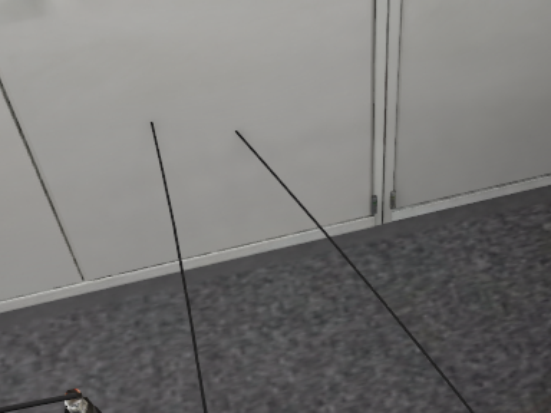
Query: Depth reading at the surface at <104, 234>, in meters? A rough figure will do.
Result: 2.4 metres
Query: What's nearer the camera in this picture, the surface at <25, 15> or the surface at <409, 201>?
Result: The surface at <25, 15>
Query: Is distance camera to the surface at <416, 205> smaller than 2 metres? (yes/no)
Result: No
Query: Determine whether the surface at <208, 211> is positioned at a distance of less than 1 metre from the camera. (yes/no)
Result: No
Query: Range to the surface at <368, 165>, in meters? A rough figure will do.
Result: 2.4 metres
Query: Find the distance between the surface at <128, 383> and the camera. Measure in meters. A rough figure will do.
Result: 2.5 metres
